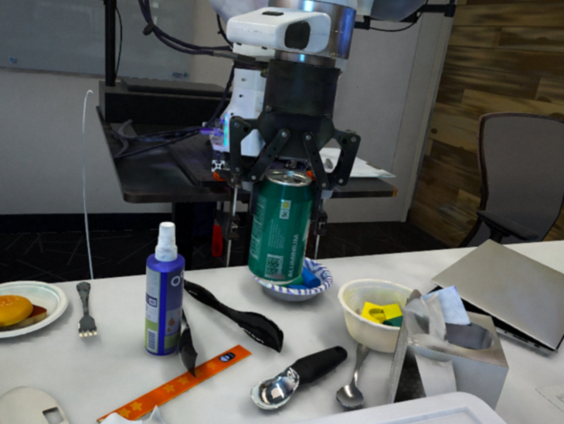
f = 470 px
> Please tell me the depth of the green soda can at 280,216 as seen from the camera. I need it in centimetres. A rough figure will do. Just the number.
51
> At what distance from the camera does the chair at 529,171 appear? I need it in centimetres. A rough figure will do. Just the number.
190
> which one closer to camera, the point at 202,182 or the silver spoon at 344,394?
silver spoon at 344,394
> The point at 100,301 and the point at 147,364: which one is nearer to the camera?
point at 147,364
> Looking at this photo, what's the depth of the point at 76,332? I need it in centimetres. A rough figure will do. Just the number.
69
> Which one is more in the foreground, the point at 323,371 or the point at 399,286?
point at 323,371
> What is the distance between the camera and the point at 147,371? I need it in centimetres. A rough figure will do. Just the number.
63
